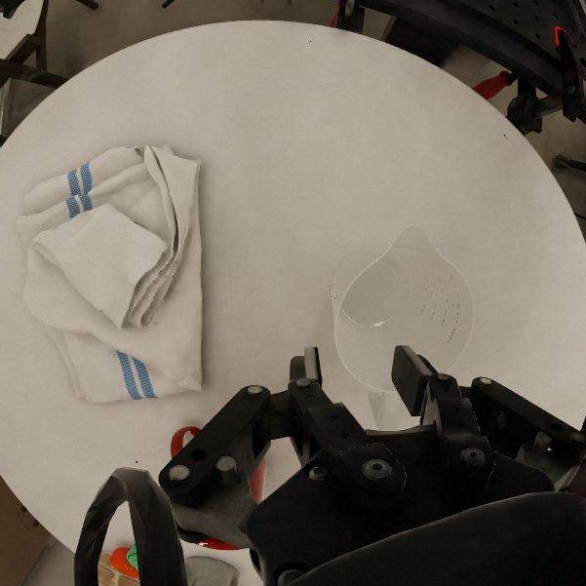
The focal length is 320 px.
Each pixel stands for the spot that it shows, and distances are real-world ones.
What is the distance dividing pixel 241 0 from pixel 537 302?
4.018 feet

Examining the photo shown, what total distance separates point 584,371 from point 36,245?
1.919 ft

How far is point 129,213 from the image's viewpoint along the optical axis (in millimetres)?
220

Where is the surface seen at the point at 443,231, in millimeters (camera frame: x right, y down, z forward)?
(120, -49, 236)

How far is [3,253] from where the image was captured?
9.52 inches

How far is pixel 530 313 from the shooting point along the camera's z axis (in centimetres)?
25.1

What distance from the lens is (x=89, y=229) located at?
0.674ft

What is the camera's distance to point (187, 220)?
0.688 feet

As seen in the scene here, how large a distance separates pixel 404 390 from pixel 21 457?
51.7 cm

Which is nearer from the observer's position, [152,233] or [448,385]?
[448,385]

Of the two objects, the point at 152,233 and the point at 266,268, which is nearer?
the point at 152,233

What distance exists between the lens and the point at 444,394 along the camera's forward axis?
0.11 m

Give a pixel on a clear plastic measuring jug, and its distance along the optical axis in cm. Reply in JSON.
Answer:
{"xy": [433, 293], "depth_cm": 21.1}

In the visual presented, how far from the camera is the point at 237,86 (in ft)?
0.69

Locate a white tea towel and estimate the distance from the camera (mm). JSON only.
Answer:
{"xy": [93, 300], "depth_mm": 217}

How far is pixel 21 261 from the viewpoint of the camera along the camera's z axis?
0.801ft

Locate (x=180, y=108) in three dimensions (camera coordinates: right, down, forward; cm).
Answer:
(-8.8, -14.5, 21.5)

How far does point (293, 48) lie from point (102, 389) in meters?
0.34

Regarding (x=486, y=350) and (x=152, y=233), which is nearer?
(x=152, y=233)
